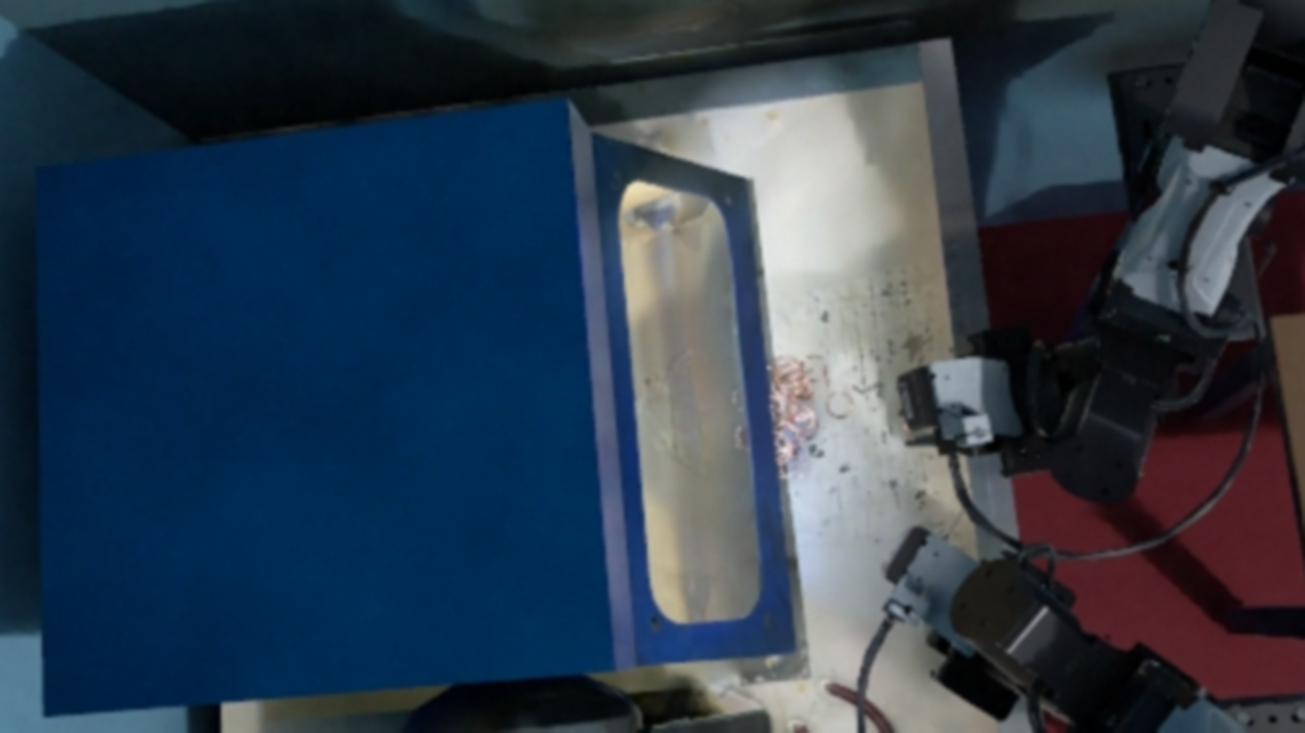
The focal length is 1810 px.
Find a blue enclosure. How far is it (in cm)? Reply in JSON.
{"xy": [222, 430], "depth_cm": 105.3}
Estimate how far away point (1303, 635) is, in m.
1.703
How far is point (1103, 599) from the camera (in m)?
2.166
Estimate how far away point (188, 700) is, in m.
1.022
